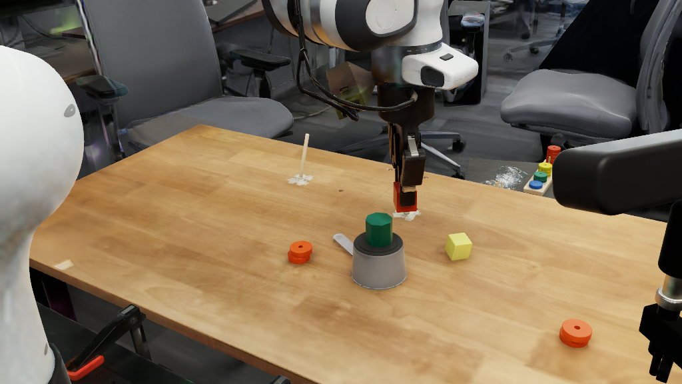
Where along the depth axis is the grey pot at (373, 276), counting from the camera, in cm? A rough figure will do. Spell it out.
Ninety centimetres.

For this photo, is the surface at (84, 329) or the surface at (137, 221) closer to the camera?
The surface at (84, 329).

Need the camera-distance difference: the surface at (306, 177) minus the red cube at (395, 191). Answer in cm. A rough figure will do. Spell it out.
Forty centimetres.

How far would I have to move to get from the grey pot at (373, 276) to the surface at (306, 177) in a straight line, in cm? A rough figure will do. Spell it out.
Forty-one centimetres.

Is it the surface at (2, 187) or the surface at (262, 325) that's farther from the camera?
The surface at (262, 325).

